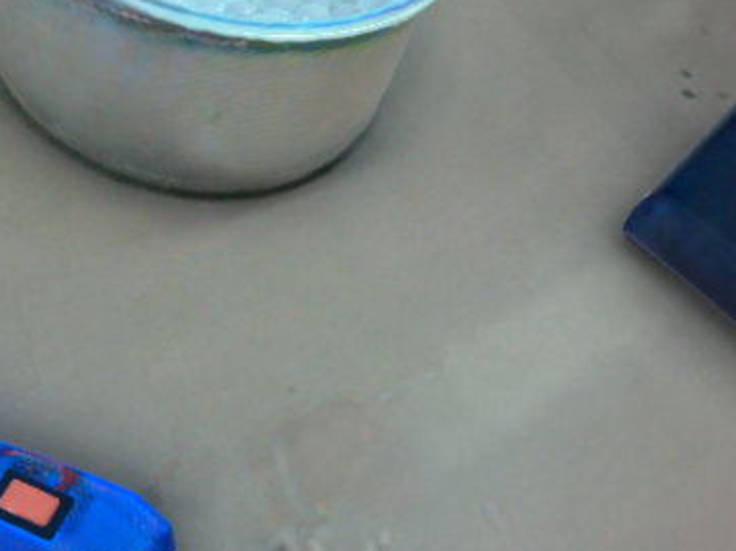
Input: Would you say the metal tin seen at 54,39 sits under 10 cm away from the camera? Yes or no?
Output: no
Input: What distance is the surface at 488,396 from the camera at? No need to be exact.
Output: The estimated depth of the surface at 488,396 from the camera is 22 cm.
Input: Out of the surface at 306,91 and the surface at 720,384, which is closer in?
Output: Between the surface at 306,91 and the surface at 720,384, the one closer to the camera is the surface at 306,91.
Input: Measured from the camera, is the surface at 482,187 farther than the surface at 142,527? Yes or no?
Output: yes
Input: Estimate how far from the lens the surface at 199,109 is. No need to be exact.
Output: Measured from the camera, the surface at 199,109 is 20 cm away.
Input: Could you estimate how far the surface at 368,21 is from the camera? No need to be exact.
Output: The distance between the lens and the surface at 368,21 is 19 cm.
